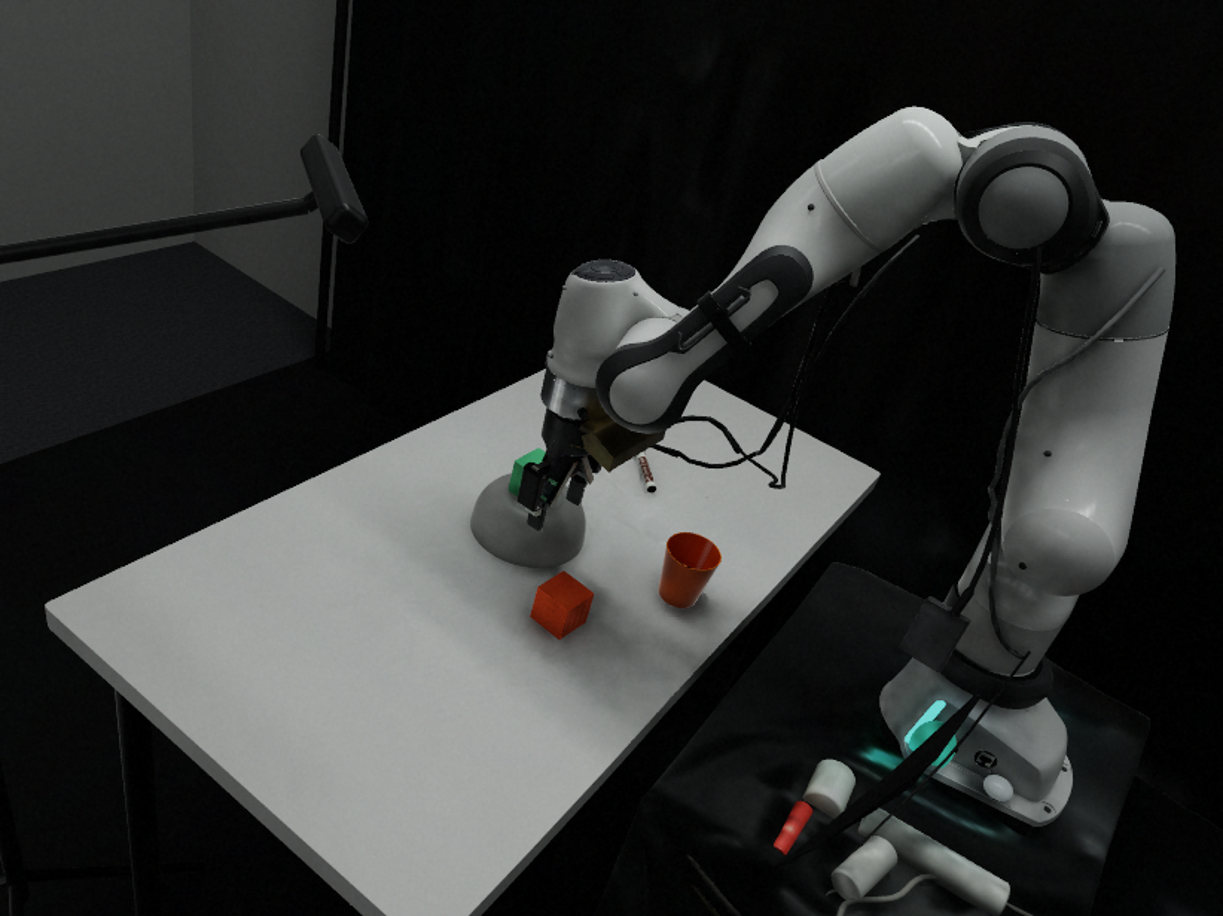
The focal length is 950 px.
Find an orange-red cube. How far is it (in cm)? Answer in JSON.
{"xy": [564, 611], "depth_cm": 120.7}
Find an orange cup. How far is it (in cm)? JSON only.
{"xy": [689, 571], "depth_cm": 127.8}
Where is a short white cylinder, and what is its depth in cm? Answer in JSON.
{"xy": [826, 781], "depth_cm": 101.8}
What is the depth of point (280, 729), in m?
1.042
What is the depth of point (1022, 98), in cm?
158.0
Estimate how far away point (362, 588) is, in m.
1.242
